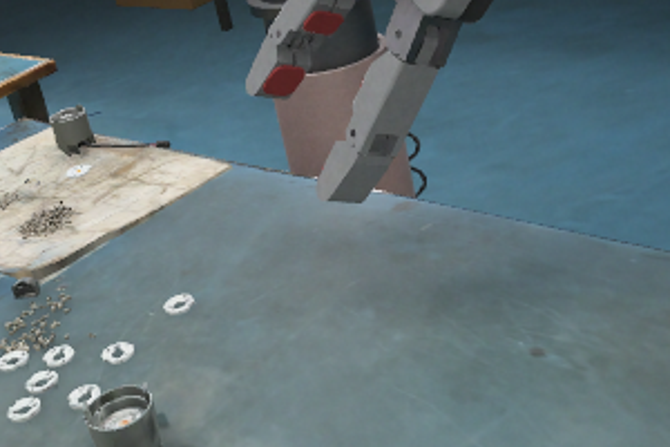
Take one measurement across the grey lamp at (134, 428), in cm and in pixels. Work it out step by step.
Physical size ≈ 4.3 cm
Endpoints: (91, 438), (158, 424)
Size in the image = √((158 − 91)² + (438 − 424)²) = 68 px
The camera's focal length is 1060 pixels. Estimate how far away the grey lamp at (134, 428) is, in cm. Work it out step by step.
Depth = focal length × physical size ÷ size in the image = 1060 × 4.3 ÷ 68 = 67.0 cm
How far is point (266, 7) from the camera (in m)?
1.263
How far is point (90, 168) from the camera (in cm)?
118.0
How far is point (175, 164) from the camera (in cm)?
114.2
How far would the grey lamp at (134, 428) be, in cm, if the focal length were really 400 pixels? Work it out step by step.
Depth = focal length × physical size ÷ size in the image = 400 × 4.3 ÷ 68 = 25.3 cm
